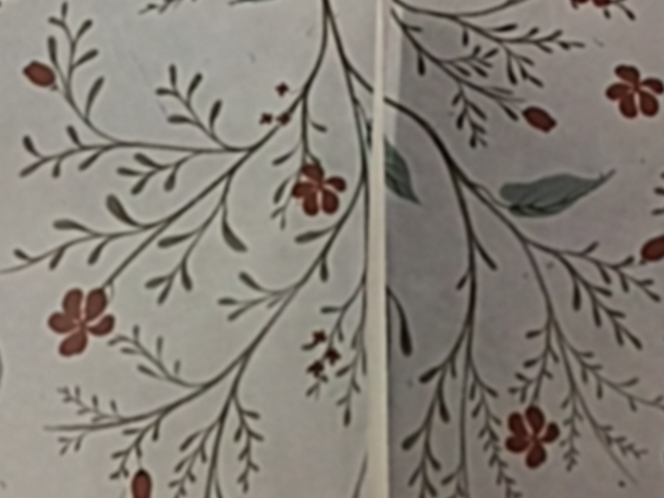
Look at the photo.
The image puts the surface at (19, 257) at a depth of 9.7 inches.
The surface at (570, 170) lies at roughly 9.7 inches from the camera.
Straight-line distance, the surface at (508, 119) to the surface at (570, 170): 0.9 inches.
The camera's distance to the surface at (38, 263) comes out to 9.6 inches.
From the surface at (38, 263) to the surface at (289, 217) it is 2.8 inches.
